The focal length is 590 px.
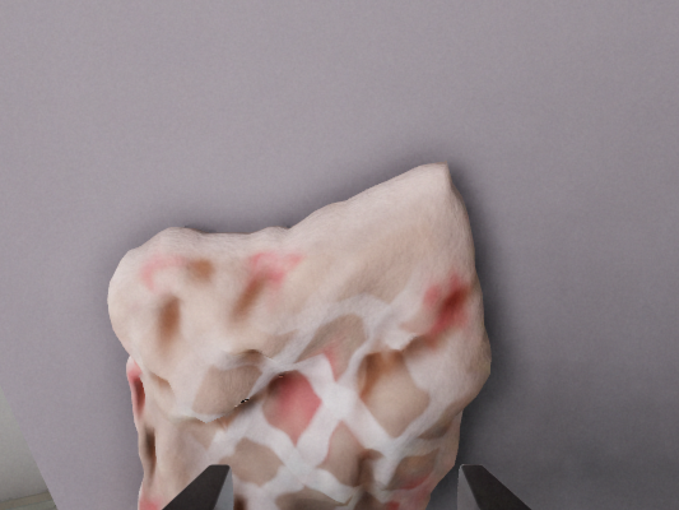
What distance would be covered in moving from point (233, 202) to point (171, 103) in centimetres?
2.7

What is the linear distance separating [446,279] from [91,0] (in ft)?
0.33

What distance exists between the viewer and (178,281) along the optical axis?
12.6 centimetres

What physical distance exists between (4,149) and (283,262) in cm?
7.3

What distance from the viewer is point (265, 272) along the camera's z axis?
5.09 inches

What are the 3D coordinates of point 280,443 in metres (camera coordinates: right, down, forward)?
(-0.014, 0.043, 0.136)

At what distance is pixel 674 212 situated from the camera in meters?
0.15

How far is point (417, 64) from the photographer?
5.27 inches

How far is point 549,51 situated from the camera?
5.25 inches

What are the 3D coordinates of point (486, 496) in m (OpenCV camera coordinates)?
(0.025, 0.041, 0.100)

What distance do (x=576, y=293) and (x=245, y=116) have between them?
0.311ft

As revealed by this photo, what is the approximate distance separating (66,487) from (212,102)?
11.8 cm

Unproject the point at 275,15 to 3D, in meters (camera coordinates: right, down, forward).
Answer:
(-0.014, -0.053, 0.130)

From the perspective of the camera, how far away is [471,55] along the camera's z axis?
133 millimetres

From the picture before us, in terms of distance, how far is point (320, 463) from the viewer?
0.433 feet

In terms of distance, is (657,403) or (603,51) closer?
(603,51)

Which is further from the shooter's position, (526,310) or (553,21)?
(526,310)

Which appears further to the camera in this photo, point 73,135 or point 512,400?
point 512,400

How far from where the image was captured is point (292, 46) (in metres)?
0.13

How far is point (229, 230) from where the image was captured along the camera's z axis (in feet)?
0.48

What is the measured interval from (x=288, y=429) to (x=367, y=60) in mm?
86
